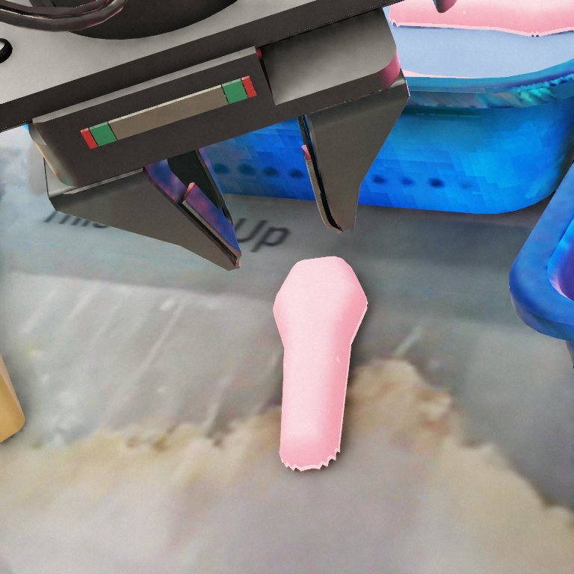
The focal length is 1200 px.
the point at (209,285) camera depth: 39.4 cm.
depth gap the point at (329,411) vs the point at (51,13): 15.7 cm.
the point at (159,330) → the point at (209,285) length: 2.4 cm.
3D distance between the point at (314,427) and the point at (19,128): 24.2 cm.
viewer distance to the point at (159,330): 38.2 cm.
